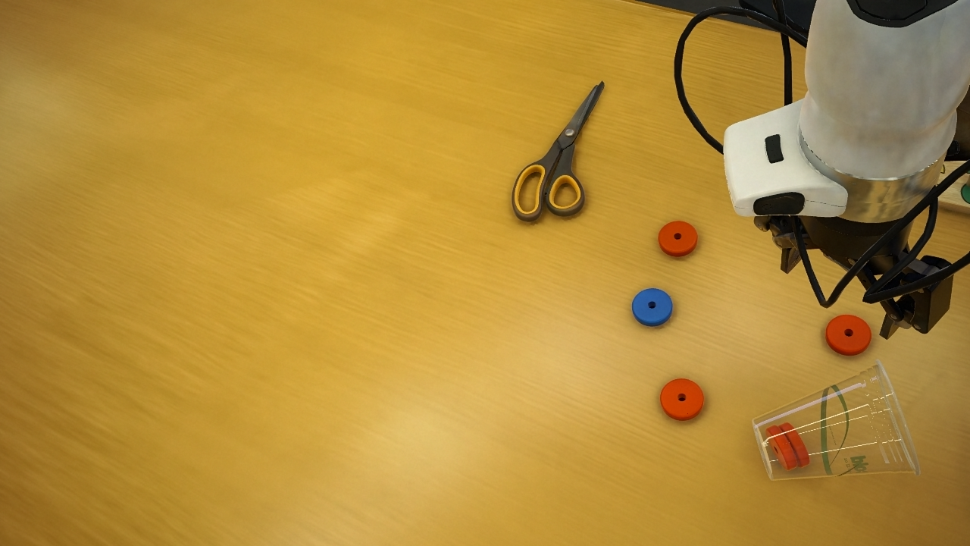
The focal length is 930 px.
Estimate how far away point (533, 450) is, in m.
0.84
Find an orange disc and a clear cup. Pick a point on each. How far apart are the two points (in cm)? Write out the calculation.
Orange disc: pixel (846, 347), depth ≈ 81.9 cm
Clear cup: pixel (860, 422), depth ≈ 71.3 cm
Gap across the image ≈ 5.8 cm
Depth gap = 81.9 − 71.3 = 10.6 cm
Straight-line distance = √(gap across the image² + depth gap²) = √(5.8² + 10.6²) = 12.1 cm
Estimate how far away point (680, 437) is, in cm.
81.6
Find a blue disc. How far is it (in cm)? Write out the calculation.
Pixel: (662, 312)
Edges: (632, 307), (672, 307)
Span in pixels = 672 − 632 = 40 px
True span ≈ 3.8 cm
Depth = focal length × true span / span in pixels = 930 × 3.8 / 40 = 88.3 cm
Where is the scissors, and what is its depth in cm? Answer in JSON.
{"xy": [569, 133], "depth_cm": 100.8}
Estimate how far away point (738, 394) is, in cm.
82.6
